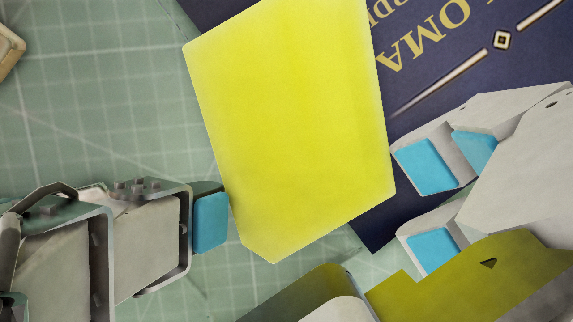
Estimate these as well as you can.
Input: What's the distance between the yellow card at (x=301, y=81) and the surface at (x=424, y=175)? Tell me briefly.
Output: 6.1 centimeters
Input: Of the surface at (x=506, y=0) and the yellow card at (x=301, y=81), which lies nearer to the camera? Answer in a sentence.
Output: The closer one is the yellow card at (x=301, y=81).
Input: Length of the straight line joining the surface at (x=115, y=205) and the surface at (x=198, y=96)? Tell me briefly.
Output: Close to 5.1 centimeters.
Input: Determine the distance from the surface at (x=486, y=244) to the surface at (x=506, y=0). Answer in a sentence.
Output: My estimate is 17.7 centimeters.
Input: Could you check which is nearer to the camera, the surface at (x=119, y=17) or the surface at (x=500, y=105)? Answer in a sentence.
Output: The nearer one is the surface at (x=500, y=105).
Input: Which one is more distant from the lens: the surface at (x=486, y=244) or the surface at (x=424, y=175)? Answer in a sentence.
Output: The surface at (x=424, y=175) is farther.
